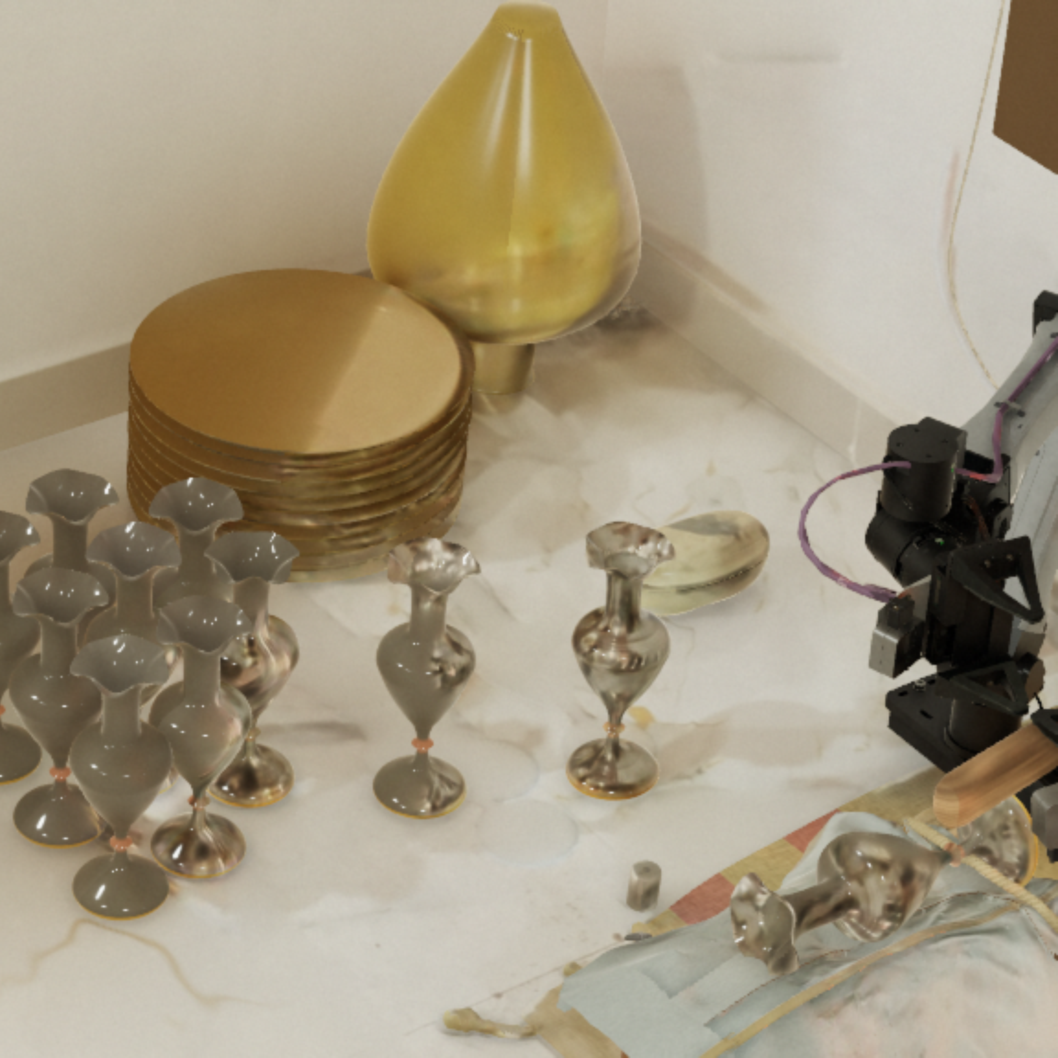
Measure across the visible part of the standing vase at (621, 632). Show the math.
Physical size ≈ 25.9 cm
Endpoints: (614, 800), (626, 521)
Size in pixels = √((626 − 614)² + (800 − 521)²) = 279 px
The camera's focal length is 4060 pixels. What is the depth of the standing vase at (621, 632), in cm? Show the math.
Depth = focal length × physical size ÷ size in pixels = 4060 × 25.9 ÷ 279 = 376.9 cm
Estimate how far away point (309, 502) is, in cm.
383.5
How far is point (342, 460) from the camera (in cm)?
380.8
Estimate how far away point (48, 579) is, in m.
3.457
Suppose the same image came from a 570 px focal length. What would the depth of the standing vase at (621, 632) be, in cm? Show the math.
Depth = focal length × physical size ÷ size in pixels = 570 × 25.9 ÷ 279 = 52.9 cm
